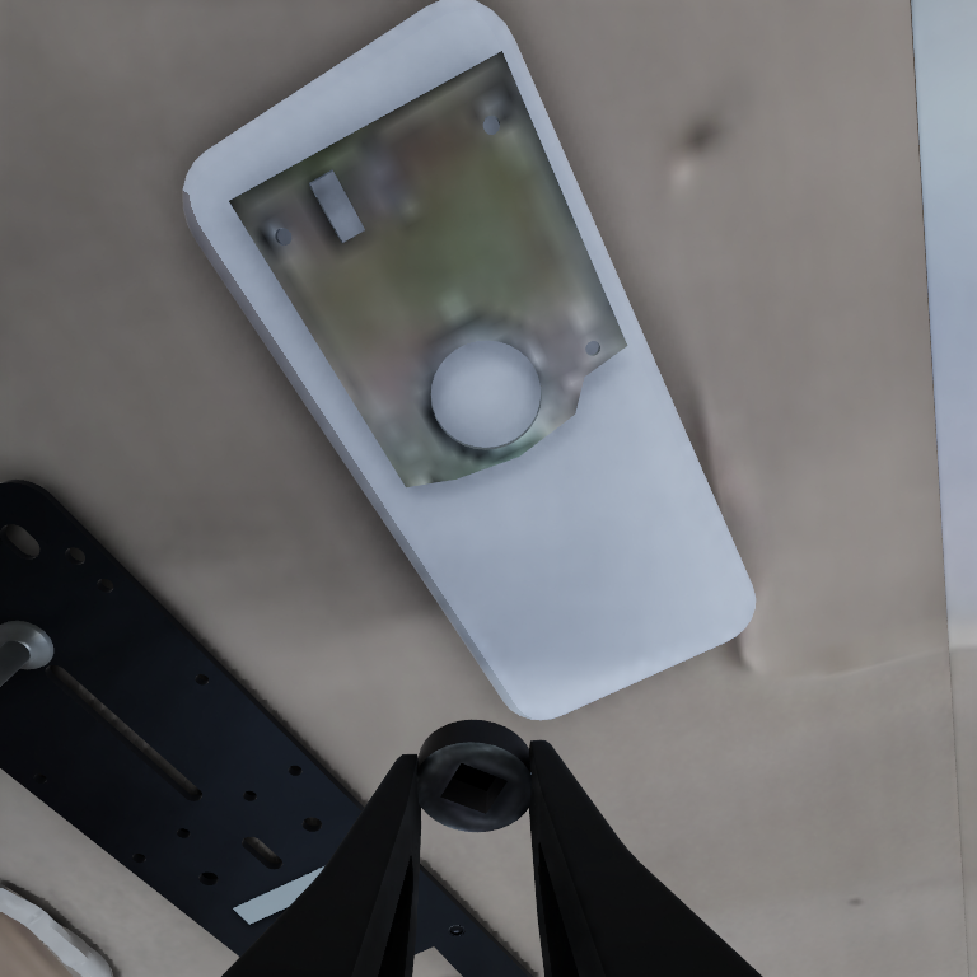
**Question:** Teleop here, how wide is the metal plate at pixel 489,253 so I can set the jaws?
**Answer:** 5.0cm

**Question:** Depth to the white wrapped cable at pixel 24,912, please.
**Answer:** 19.6cm

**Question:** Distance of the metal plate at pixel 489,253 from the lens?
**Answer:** 10.6cm

